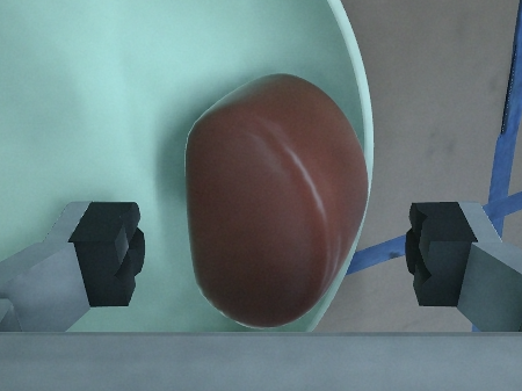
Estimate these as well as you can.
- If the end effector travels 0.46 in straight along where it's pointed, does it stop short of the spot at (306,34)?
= yep
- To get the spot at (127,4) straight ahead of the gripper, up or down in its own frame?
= up
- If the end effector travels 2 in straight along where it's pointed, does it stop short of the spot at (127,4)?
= nope
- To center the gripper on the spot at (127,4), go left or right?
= left
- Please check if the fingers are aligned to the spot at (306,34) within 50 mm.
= yep
